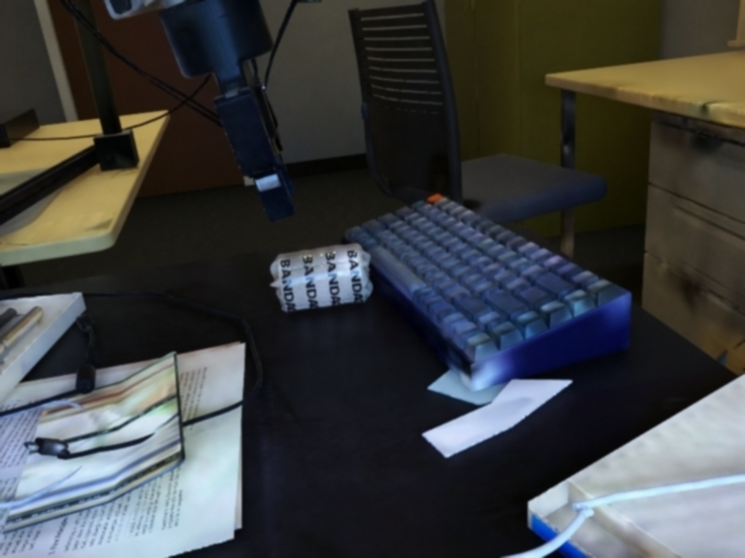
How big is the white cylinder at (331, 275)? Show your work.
Actual span ≈ 8.4 cm
Opposite edges: (270, 284), (368, 271)
Span in the image = √((368 - 270)² + (284 - 271)²) = 99 px
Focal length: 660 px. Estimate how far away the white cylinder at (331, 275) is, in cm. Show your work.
Depth = focal length · actual span / span in the image = 660 · 8.4 / 99 = 56.0 cm
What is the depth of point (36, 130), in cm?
174.1
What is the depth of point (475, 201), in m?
1.69
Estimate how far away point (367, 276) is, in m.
0.57
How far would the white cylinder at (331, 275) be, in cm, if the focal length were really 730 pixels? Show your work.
Depth = focal length · actual span / span in the image = 730 · 8.4 / 99 = 61.9 cm
